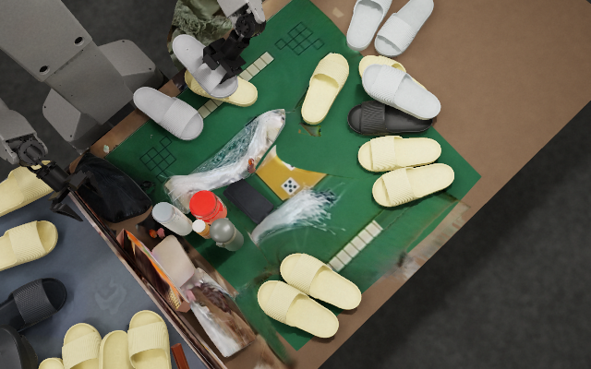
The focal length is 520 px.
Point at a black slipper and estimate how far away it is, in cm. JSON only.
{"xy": [37, 303], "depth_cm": 143.8}
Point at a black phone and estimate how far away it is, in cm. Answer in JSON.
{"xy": [251, 205], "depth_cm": 164.2}
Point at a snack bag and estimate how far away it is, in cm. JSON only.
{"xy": [154, 267], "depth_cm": 145.9}
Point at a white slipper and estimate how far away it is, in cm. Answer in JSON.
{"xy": [175, 112], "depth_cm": 166.4}
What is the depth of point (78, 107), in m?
1.72
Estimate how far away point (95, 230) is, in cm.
154.9
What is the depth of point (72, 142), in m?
2.15
